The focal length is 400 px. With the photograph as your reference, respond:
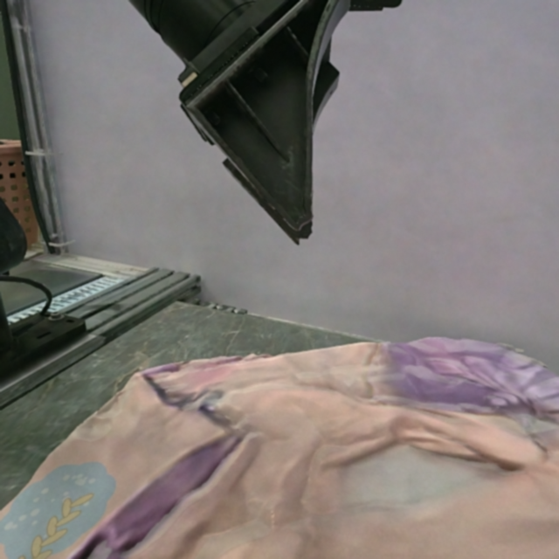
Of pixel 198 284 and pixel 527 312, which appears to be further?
pixel 198 284

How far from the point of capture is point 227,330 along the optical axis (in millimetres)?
480

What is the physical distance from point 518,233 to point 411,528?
1.163ft

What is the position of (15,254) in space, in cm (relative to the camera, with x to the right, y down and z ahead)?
(-23.2, -2.2, 34.7)

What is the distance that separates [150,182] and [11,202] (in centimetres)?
27.4

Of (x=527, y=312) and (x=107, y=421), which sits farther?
(x=527, y=312)

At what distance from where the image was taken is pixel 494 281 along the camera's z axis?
1.583 feet

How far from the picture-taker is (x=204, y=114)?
0.669 feet

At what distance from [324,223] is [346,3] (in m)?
0.34

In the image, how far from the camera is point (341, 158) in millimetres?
501

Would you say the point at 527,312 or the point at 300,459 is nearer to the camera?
the point at 300,459

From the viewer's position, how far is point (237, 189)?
1.865 feet

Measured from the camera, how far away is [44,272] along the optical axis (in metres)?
0.62

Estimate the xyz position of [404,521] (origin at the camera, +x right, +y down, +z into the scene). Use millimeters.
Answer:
(78, 152, 247)

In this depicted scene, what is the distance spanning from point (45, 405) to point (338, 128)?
1.412 feet

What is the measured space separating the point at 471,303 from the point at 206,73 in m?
0.44

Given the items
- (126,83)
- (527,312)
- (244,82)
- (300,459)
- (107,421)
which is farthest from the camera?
(126,83)

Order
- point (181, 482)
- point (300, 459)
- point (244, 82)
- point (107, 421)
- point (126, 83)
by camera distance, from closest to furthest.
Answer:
point (244, 82), point (181, 482), point (300, 459), point (107, 421), point (126, 83)

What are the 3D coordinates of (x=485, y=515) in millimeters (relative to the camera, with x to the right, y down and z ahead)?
(132, 151, 254)

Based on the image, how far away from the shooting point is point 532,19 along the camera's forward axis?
391 millimetres

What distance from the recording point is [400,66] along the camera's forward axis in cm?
44.5

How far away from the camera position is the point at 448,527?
0.25 metres

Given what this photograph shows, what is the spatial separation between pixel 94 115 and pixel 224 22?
0.49 metres
